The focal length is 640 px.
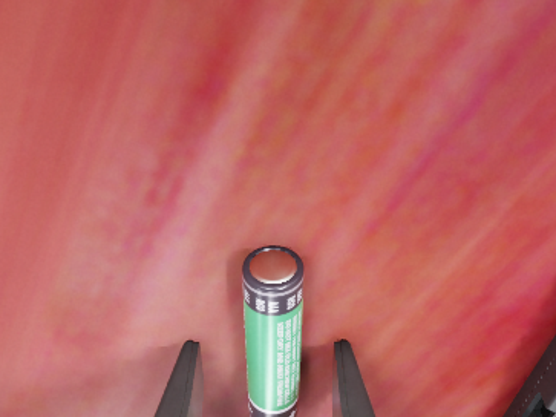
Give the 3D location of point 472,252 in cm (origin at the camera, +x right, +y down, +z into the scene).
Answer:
(3.3, 0.7, 10.9)

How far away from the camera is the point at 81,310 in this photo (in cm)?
12.0

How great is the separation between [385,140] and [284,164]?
16mm

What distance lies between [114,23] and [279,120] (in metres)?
0.03

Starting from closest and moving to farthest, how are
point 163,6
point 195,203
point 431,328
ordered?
point 163,6 < point 195,203 < point 431,328

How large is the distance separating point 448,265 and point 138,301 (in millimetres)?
56

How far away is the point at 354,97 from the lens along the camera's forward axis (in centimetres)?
8.9

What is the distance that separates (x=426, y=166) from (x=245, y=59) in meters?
0.03

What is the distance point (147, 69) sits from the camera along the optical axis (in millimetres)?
87

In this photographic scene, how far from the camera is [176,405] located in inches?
4.40

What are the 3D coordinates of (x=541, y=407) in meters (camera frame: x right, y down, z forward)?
(0.053, 0.040, 0.129)

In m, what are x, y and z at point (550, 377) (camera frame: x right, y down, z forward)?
(0.052, 0.032, 0.121)

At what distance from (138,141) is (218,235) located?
0.071 ft

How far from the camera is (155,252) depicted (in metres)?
0.11

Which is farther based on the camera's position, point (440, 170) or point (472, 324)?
point (472, 324)

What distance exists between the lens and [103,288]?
11.6 cm

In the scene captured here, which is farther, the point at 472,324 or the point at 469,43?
the point at 472,324

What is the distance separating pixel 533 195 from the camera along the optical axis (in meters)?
0.10

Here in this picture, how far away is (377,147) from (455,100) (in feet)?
0.04

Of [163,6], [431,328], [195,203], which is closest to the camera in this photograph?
[163,6]

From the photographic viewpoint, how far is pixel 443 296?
0.12 m

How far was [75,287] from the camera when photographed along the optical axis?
0.379 feet

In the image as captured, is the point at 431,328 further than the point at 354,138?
Yes
